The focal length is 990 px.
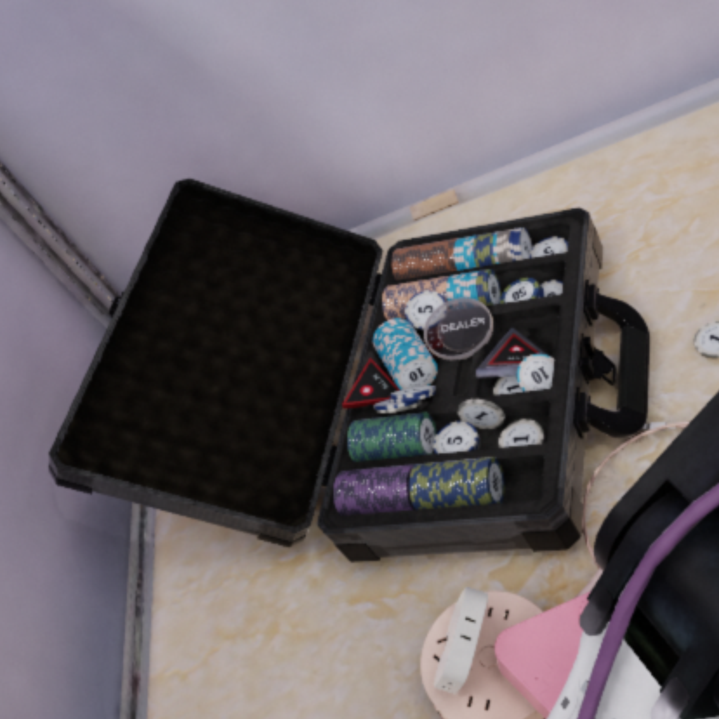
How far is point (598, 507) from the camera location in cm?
77.4

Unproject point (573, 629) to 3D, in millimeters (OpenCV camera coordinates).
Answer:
(148, 185, 659)

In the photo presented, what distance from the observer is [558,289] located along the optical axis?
0.889 metres

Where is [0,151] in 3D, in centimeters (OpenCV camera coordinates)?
(-34.7, -20.3, 103.1)

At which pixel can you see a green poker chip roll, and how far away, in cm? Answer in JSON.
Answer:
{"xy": [388, 431], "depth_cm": 82.5}

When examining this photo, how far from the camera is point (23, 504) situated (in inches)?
36.00

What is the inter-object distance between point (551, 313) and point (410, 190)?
31.0 cm

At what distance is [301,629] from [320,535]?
0.286 ft

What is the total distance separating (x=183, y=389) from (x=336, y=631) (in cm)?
24.2

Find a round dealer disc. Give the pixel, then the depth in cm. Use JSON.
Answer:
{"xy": [464, 315], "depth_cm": 87.7}

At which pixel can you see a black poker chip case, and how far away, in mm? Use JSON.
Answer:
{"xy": [226, 369], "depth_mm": 888}

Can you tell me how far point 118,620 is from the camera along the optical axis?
3.221ft

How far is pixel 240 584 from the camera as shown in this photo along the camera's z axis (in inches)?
34.74

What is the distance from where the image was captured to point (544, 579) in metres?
0.756

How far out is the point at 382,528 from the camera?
78.1cm

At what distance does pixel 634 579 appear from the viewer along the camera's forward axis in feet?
1.249
